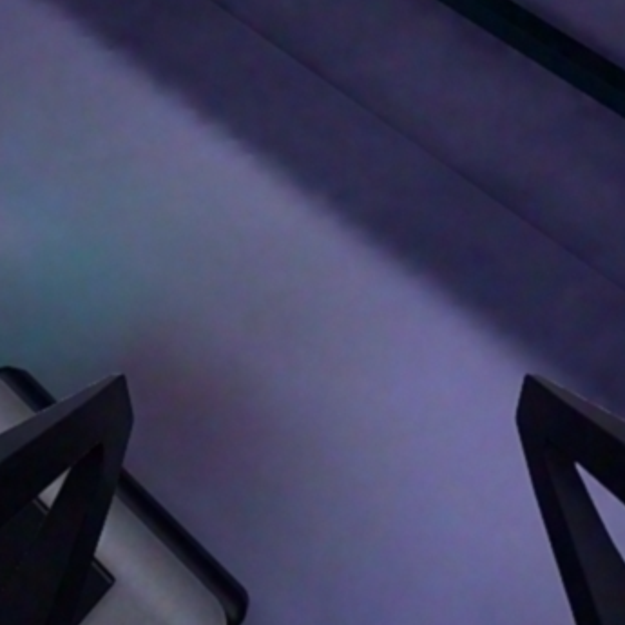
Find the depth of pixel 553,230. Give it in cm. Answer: 89.2 cm
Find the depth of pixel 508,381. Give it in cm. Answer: 83.6 cm
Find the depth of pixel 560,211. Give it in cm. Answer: 90.0 cm
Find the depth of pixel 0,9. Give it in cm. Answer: 103.0 cm
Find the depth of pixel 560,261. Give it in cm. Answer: 87.8 cm
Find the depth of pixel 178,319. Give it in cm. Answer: 87.6 cm
